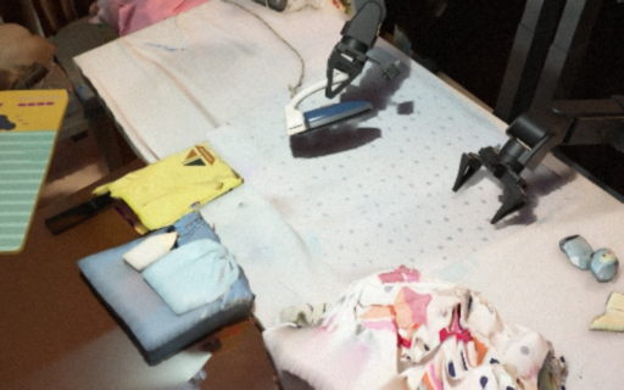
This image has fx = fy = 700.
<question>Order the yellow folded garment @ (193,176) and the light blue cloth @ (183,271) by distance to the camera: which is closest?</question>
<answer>the light blue cloth</answer>
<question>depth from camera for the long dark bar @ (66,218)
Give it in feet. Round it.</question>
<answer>4 ft</answer>
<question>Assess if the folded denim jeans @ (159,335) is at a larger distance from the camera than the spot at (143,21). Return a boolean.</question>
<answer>false</answer>
